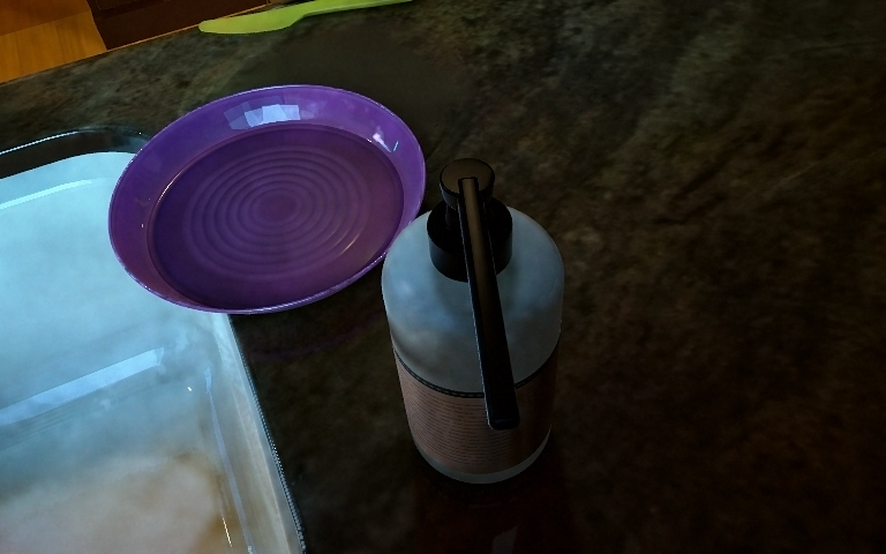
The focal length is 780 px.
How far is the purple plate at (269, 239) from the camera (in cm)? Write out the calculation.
Physical size: about 18.5 cm
Edge pixels: (113, 251), (421, 149)
Size in pixels = sqrt((421 - 113)^2 + (251 - 149)^2) = 324 px
Depth = focal length * physical size / size in pixels = 780 * 18.5 / 324 = 44.5 cm
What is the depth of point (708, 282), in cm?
41.7
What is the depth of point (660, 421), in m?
0.367
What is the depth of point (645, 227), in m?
0.443
